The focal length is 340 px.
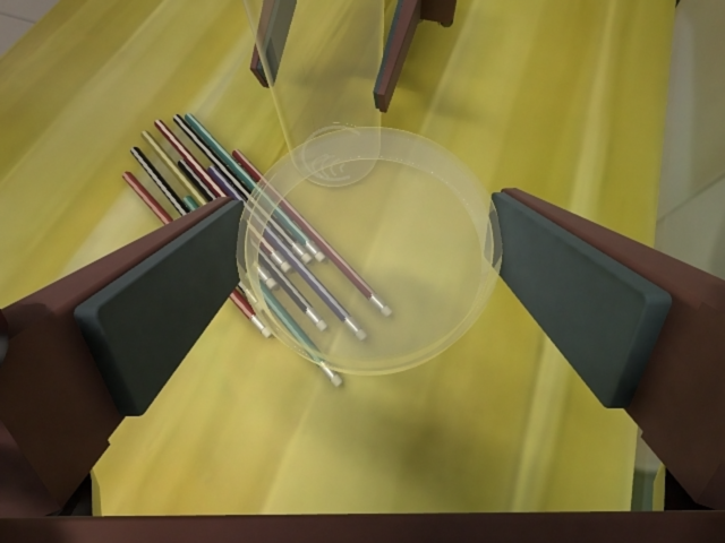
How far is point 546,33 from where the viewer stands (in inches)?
12.89

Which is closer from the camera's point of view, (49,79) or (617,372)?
(617,372)

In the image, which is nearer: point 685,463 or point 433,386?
point 685,463

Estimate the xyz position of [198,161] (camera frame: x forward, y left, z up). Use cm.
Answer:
(28.2, 13.5, 9.1)

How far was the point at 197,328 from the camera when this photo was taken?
2.75 inches

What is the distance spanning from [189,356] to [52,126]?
0.253m

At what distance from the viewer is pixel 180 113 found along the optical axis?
301mm

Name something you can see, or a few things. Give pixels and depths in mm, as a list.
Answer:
- black pencil (164, 189): 264 mm
- yellow pencil (194, 194): 261 mm
- purple pencil (222, 183): 265 mm
- clear plastic jar lid (419, 229): 91 mm

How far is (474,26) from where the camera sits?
33.3 centimetres

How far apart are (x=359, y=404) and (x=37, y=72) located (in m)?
0.422

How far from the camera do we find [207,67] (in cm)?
32.2

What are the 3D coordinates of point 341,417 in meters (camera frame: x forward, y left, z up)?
(0.209, 0.013, -0.089)

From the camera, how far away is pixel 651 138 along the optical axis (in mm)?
280

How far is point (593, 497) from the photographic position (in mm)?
191

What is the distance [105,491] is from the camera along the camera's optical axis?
198mm

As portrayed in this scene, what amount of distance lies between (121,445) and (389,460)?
0.527 ft

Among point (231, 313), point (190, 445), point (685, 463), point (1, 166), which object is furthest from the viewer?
point (1, 166)

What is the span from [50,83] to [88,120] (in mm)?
68
